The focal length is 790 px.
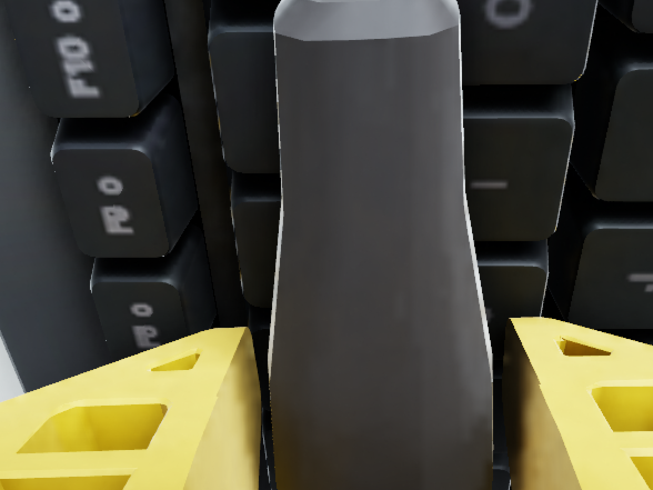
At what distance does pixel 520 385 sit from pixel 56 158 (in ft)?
0.177

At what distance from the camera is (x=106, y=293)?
0.093m

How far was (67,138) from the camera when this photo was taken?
8.2cm

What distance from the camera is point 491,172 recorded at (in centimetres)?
8.1

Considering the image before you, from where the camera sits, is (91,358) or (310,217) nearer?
(310,217)

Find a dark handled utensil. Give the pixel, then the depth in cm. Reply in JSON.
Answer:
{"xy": [384, 106], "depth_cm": 5.9}

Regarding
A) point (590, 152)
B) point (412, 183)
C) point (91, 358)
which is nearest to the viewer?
point (412, 183)

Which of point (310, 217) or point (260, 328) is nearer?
point (310, 217)

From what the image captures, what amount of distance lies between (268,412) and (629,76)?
0.212 ft

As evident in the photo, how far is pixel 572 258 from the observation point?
0.091 metres

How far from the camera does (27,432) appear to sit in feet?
0.226

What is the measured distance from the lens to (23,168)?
0.091 m

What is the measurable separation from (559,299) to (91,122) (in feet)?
0.191

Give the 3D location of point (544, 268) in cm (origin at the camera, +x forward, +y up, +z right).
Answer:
(8.9, -0.3, 2.5)

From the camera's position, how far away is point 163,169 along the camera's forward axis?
8.4 cm

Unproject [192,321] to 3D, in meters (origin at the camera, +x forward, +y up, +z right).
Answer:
(0.097, -0.009, -0.016)

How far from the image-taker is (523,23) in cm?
7.1

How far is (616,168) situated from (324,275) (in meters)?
0.034
